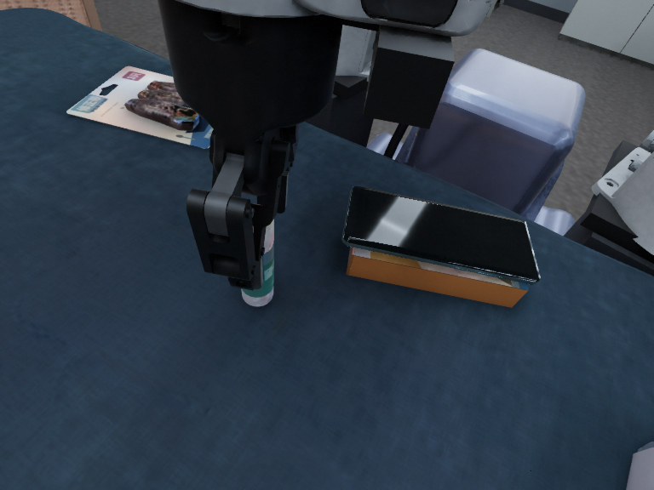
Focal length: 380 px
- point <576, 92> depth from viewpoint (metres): 0.58
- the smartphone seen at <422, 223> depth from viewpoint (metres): 0.34
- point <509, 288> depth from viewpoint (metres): 0.32
